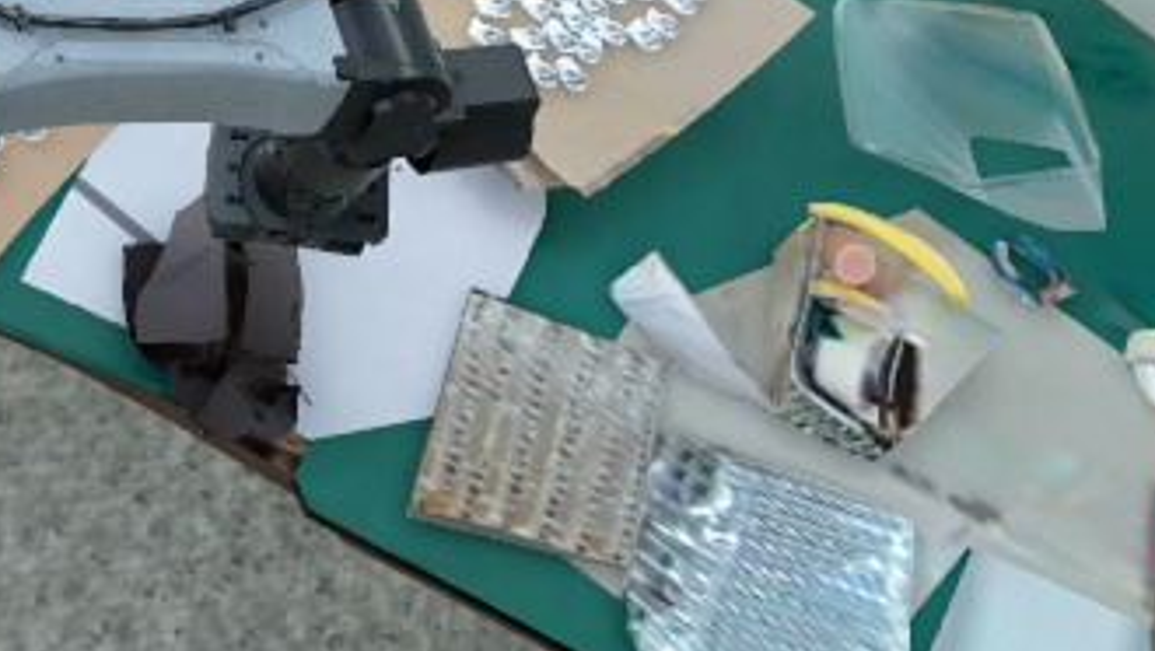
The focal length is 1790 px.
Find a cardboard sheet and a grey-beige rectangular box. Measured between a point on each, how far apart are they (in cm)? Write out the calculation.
Cardboard sheet: pixel (617, 120), depth: about 141.0 cm
Grey-beige rectangular box: pixel (897, 330), depth: about 152.6 cm
Gap across the image: about 28.9 cm
Depth gap = 152.6 - 141.0 = 11.6 cm
Distance = sqrt(gap across the image^2 + depth gap^2) = sqrt(28.9^2 + 11.6^2) = 31.1 cm
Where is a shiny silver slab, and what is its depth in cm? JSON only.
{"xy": [747, 558], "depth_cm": 138.1}
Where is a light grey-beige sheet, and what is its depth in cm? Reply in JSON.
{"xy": [1016, 470], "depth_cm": 159.6}
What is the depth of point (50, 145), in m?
1.266
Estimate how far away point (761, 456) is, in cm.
145.6
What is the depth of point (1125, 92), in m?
1.968
